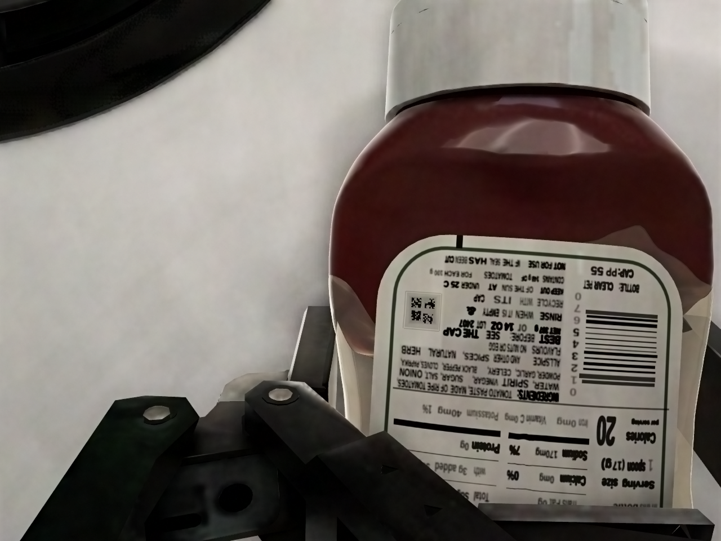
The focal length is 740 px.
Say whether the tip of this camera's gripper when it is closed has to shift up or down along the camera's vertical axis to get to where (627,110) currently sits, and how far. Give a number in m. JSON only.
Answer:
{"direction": "up", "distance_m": 0.043}

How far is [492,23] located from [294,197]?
70 mm

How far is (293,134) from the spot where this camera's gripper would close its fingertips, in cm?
6.8

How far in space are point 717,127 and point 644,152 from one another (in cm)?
7.2

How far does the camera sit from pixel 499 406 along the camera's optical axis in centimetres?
12.7

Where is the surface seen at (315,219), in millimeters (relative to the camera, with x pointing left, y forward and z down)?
(11, 181, -13)

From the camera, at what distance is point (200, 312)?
0.18 m

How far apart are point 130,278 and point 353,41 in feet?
0.26

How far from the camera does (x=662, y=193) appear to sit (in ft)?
0.42

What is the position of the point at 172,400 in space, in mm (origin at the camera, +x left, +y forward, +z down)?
(29, 113, 20)

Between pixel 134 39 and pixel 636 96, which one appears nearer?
pixel 636 96

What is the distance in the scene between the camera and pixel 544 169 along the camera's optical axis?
0.13 meters

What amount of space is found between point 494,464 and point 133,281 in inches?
3.89

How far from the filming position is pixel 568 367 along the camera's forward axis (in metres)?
0.13

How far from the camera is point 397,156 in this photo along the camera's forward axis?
13.1 cm

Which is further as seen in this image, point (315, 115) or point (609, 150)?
point (315, 115)

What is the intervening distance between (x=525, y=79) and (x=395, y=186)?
29mm

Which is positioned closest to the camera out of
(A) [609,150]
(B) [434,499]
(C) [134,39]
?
(B) [434,499]

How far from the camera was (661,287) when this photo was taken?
131 mm

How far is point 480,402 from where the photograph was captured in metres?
0.13

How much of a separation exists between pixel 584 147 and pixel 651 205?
0.02 m

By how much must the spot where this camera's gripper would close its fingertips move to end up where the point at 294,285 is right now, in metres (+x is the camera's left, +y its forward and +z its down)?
(0.047, 0.010, -0.011)

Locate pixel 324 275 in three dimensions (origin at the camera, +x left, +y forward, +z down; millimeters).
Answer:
(9, 180, 1)

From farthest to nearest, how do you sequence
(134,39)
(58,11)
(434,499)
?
(58,11) > (134,39) > (434,499)

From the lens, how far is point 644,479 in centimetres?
12.8

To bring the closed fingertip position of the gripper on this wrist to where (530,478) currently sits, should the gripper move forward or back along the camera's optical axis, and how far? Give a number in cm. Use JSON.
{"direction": "back", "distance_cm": 4.3}
